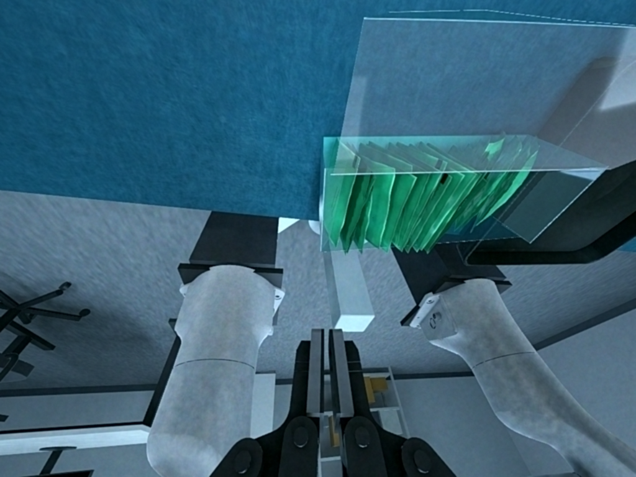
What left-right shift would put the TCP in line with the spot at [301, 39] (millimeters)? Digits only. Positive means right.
-18
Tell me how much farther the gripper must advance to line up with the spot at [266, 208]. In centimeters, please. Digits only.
20.6
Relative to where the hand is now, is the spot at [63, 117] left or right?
left
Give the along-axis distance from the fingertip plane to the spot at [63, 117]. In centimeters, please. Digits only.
17.2
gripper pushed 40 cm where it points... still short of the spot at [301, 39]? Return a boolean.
False
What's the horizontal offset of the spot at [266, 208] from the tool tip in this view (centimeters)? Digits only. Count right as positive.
-7.5
